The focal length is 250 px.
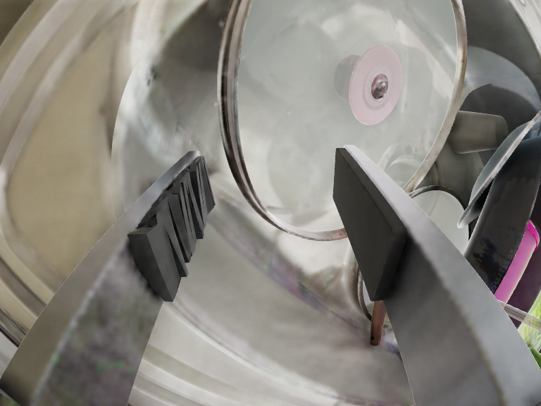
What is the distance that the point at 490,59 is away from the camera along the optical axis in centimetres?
17.4

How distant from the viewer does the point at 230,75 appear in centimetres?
8.8

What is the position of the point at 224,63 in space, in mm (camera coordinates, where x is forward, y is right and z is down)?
(88, -18, -56)

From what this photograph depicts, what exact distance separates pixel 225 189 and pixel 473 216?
30.2 cm

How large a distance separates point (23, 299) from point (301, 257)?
21.8 cm

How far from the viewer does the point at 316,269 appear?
0.240 meters

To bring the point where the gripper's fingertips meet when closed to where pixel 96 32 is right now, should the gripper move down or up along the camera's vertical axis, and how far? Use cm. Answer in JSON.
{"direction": "up", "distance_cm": 5.1}

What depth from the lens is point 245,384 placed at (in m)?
0.100

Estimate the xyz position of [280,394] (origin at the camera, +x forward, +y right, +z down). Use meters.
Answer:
(0.107, 0.005, 0.102)

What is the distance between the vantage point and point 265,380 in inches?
4.07

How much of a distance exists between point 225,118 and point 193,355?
0.104 metres

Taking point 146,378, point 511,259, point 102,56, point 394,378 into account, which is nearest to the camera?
point 102,56

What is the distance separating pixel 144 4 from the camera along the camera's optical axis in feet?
0.204

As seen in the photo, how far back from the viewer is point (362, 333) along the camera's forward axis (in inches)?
10.11

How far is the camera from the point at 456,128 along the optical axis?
0.728 ft

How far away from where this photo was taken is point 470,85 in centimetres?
22.4

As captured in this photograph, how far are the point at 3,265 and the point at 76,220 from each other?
5.0 cm

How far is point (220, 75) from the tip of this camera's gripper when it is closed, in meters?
0.047

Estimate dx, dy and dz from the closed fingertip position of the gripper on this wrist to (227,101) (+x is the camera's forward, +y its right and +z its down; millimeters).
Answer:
(12, -18, -32)

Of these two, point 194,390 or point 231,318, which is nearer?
point 194,390

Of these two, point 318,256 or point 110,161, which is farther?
point 318,256

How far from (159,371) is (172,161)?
4.35 inches

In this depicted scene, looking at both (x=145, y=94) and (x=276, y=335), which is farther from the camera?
(x=276, y=335)

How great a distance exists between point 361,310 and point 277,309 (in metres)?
0.142

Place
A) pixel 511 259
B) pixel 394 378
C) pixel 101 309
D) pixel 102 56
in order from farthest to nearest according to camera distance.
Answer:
pixel 394 378 > pixel 511 259 > pixel 102 56 > pixel 101 309

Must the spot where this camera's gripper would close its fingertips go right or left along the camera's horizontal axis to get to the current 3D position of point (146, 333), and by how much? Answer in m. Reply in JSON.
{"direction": "left", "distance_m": 0.025}

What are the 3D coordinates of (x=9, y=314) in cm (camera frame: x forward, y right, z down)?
(6.1, -11.9, 5.1)
